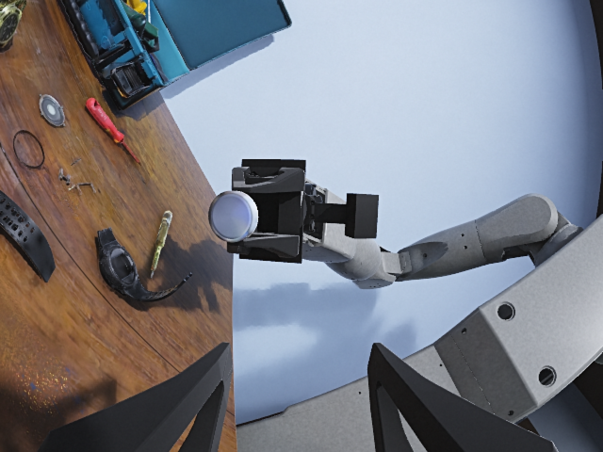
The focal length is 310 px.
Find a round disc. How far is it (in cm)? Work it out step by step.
Pixel: (236, 221)
Opposite edges: (233, 191), (233, 242)
Apparent size = 242 - 191 = 51 px
True size ~ 3.5 cm
Distance from the camera = focal length * true size / apparent size = 310 * 3.5 / 51 = 21.3 cm
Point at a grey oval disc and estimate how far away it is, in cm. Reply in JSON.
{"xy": [56, 115], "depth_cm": 24.6}
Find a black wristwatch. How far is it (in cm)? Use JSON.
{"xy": [117, 264], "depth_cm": 27.2}
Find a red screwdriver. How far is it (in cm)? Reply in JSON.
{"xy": [91, 103], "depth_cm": 30.8}
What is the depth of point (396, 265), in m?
0.744
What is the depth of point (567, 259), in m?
0.372
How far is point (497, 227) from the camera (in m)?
0.586
